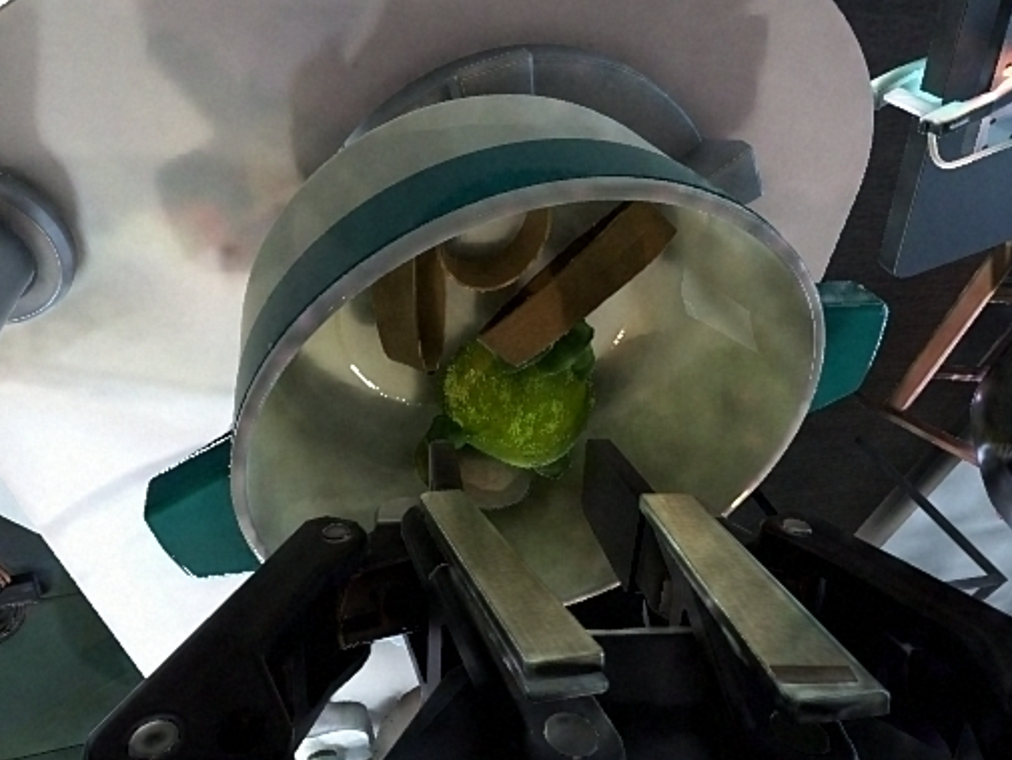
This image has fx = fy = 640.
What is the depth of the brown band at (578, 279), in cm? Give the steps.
Actual size ≈ 5.3 cm
Opposite edges: (491, 352), (661, 211)
Apparent size = √((661 - 491)² + (352 - 211)²) = 221 px
Distance from the camera = focal length · actual size / apparent size = 640 · 5.3 / 221 = 15.3 cm
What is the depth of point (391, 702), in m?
0.39
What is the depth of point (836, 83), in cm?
19.0
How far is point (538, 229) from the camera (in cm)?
15.5
